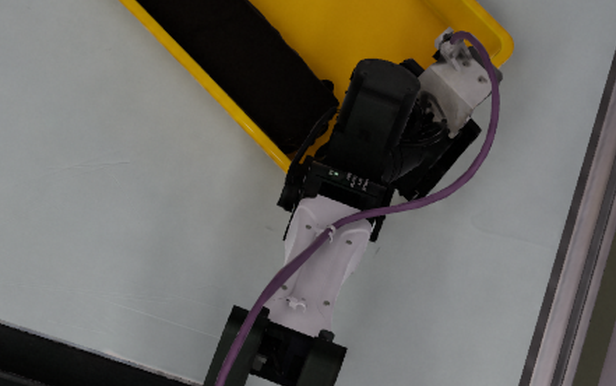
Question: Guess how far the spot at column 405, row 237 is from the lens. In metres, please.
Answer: 2.0

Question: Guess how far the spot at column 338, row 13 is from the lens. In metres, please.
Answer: 2.0

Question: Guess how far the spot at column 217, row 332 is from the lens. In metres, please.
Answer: 1.9

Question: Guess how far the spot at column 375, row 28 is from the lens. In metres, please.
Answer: 2.0

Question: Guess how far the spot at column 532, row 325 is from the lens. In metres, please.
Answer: 1.9

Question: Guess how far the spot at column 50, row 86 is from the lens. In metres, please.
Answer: 2.0

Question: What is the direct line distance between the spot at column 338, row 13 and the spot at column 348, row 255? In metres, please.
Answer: 0.5

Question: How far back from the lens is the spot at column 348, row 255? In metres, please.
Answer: 1.6

